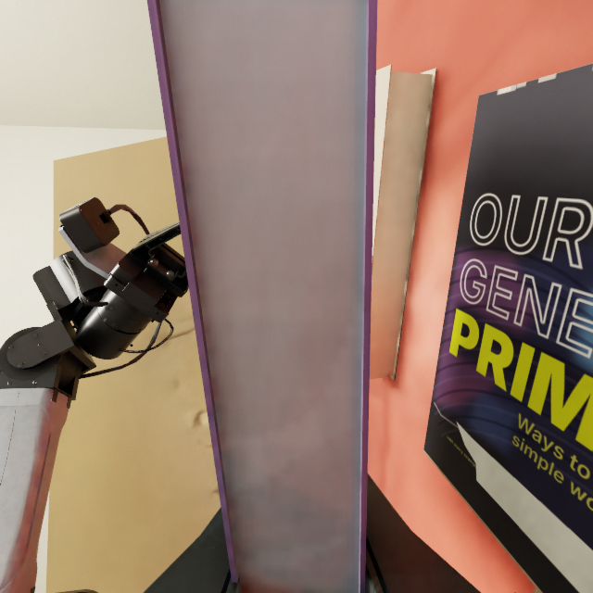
Which one is less deep in the scene, the spot at (488, 538) or the spot at (83, 510)? spot at (488, 538)
What's the depth to the spot at (54, 368)? Give it in centimeters. Just the number. 37.0
Does the spot at (11, 467) lie beyond 62 cm of the camera? Nope
Is the spot at (571, 217) more in the foreground than the spot at (431, 359)? Yep
Tell me if the spot at (588, 410) is nearer to the camera than 6 cm. Nope
